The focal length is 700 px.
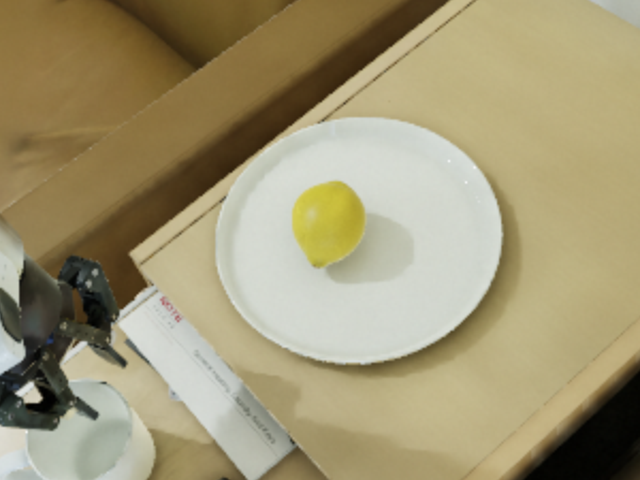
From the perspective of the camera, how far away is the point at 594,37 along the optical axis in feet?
2.587

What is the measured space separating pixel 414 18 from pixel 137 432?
25.35 inches

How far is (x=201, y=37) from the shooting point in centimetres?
114.9

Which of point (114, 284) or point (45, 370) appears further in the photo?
point (114, 284)

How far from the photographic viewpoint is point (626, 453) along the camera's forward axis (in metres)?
1.254

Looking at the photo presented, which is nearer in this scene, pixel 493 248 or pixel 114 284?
pixel 493 248

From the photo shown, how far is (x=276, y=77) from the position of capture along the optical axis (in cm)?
85.1

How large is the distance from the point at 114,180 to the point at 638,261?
53.6 centimetres

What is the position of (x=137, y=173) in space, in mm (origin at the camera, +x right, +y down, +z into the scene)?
(-208, -72, 789)

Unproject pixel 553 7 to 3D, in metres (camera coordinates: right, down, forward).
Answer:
(0.241, -0.238, 0.814)

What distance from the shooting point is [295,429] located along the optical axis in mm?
590

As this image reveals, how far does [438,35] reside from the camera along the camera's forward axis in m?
0.809

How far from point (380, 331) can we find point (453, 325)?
6.2 cm

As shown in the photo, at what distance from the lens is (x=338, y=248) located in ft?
2.046

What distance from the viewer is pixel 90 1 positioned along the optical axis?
1323 millimetres

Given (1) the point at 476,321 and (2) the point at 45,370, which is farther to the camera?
(1) the point at 476,321

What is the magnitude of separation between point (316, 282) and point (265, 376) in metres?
0.102
